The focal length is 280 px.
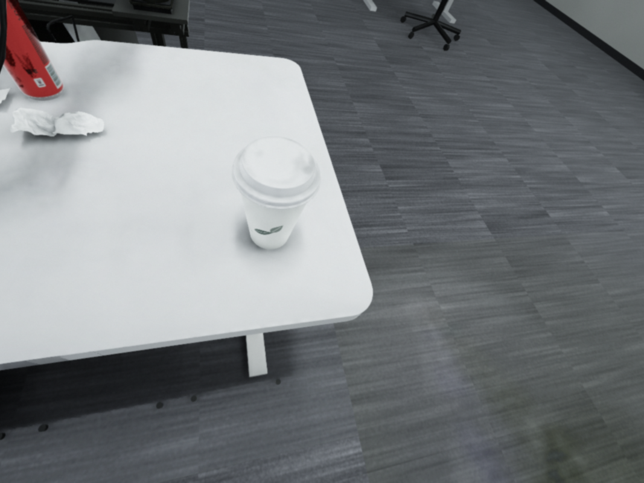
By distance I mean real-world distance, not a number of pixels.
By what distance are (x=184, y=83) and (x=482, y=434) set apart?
1.381 meters

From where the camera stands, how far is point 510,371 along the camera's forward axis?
117.9 centimetres

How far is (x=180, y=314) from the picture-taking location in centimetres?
29.3

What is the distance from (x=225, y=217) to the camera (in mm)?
372

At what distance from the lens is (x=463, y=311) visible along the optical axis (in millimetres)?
1277

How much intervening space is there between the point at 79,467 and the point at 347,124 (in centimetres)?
195.7

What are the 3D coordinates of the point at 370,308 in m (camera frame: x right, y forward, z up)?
(0.197, 1.174, -0.280)

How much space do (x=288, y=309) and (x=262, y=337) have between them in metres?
0.729

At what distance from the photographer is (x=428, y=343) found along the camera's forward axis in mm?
1157

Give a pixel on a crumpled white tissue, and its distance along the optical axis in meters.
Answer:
(38, 118), 0.357 meters

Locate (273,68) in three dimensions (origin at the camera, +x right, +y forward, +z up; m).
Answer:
(-0.108, 0.595, 0.377)

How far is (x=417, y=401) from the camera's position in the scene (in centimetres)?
102.8

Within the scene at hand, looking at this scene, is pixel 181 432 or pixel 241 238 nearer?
pixel 241 238

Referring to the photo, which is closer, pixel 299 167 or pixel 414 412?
pixel 299 167

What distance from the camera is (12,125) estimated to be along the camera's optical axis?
332 mm

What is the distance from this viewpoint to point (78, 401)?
2.561 ft

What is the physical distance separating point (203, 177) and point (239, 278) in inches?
6.75

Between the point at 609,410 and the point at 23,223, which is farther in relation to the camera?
the point at 609,410
